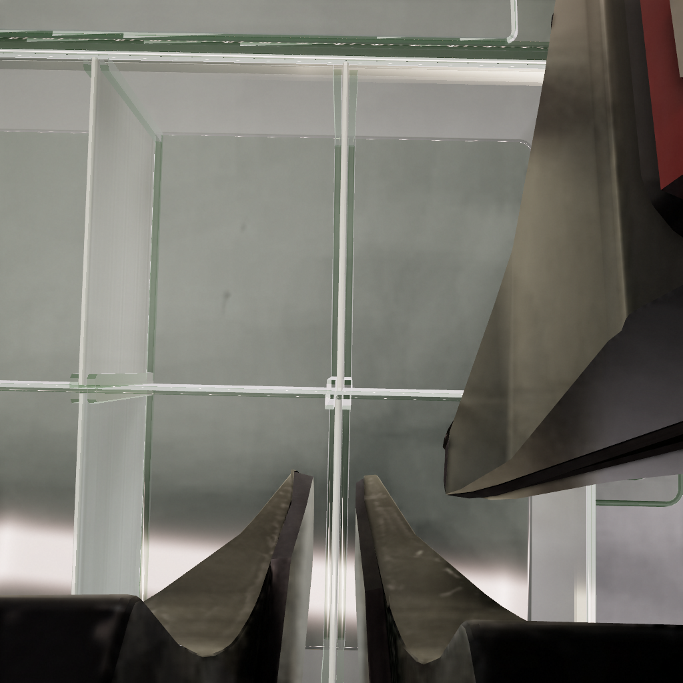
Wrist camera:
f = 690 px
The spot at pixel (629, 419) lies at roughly 0.081 m from the camera.
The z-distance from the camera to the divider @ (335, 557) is 0.125 m.
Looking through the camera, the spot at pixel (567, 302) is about 0.079 m away.
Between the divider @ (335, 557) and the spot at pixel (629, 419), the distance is 0.064 m.
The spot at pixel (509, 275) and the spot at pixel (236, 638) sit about 0.072 m from each other.
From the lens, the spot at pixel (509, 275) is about 0.114 m away.
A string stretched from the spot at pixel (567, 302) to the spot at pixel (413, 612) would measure 0.039 m.
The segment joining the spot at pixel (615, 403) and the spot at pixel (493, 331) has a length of 0.041 m.
